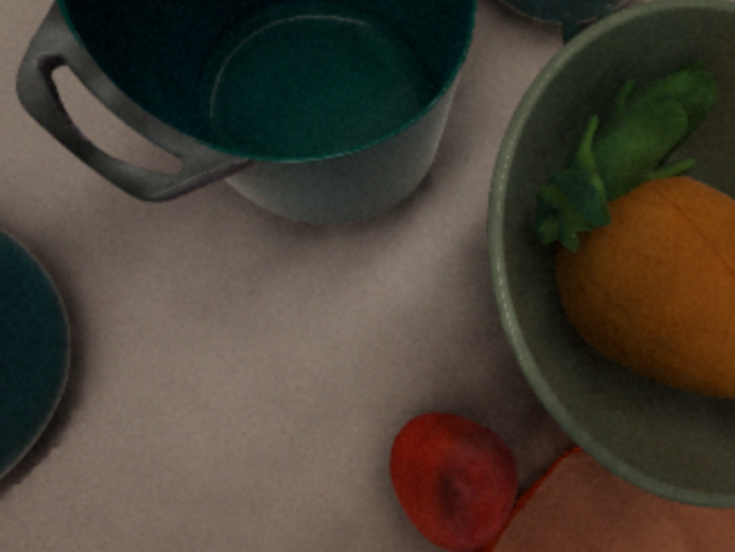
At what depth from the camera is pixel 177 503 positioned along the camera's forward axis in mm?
200

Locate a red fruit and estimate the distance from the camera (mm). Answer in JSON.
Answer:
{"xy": [451, 496], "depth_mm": 144}

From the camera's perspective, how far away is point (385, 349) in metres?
0.20

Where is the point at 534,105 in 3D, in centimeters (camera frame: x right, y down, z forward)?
(5.3, -5.1, 12.3)

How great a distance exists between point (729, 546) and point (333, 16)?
0.31 m

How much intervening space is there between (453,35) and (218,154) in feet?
0.32

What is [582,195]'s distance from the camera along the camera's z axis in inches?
5.34

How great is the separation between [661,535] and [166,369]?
0.23 meters

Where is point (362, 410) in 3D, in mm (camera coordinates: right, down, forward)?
(4, 63, 199)

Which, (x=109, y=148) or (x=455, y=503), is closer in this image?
(x=455, y=503)

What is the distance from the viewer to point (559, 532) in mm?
165

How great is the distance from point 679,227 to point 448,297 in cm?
10.6

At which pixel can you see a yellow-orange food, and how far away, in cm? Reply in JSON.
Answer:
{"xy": [670, 277], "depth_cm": 12.0}

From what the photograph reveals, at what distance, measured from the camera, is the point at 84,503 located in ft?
0.67

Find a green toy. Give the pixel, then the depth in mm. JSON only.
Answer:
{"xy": [675, 116], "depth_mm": 121}

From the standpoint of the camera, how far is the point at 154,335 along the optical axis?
0.692 ft

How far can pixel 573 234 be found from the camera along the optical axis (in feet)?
0.47

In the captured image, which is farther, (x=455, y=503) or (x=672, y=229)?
(x=455, y=503)

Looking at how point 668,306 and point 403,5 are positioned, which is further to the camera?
point 403,5

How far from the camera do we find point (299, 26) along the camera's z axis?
22.5 cm
